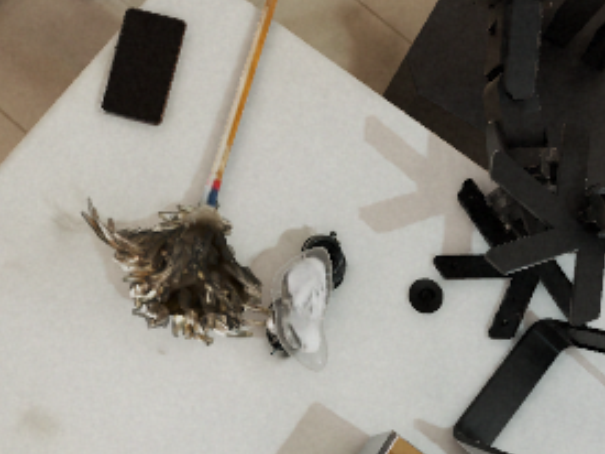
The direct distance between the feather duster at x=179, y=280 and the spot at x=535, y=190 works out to 0.46 meters.
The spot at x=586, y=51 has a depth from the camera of 2.01 meters.
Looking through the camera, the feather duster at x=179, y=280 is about 1.19 meters away.
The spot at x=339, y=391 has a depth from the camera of 1.27 meters.
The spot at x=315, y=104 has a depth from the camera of 1.38 meters.
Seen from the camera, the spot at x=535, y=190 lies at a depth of 1.17 meters.
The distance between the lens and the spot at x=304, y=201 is 1.34 meters.
